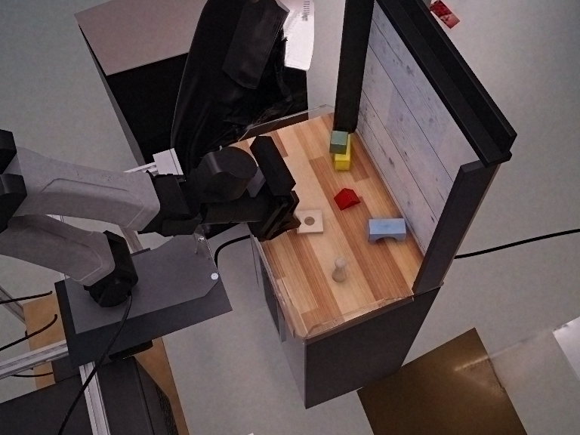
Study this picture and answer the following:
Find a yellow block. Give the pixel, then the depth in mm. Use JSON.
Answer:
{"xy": [342, 159], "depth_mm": 1072}

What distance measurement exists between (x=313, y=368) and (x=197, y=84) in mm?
601

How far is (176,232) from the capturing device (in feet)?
2.696

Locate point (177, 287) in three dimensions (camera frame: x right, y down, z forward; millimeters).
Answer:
(-178, 111, 959)

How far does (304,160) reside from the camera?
43.67 inches

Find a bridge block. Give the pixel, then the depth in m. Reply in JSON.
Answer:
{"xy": [382, 229], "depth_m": 1.003}

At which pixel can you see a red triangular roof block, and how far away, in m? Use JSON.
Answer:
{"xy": [345, 194], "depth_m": 1.050}

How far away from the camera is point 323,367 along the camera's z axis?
1.150 m

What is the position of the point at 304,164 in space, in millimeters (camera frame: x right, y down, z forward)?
(27, -97, 1105)

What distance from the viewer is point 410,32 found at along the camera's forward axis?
2.490 feet

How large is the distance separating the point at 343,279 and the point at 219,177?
30.3cm

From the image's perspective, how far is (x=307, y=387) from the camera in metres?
1.236

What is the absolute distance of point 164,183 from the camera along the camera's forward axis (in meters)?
0.813

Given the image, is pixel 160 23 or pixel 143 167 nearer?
pixel 143 167

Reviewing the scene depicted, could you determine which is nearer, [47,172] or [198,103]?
[47,172]

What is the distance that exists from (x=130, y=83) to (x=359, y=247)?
61.9cm

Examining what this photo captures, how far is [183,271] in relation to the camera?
973 millimetres

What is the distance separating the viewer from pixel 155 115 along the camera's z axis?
4.045 ft

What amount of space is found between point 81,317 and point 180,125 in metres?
0.426

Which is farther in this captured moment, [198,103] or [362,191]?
[198,103]
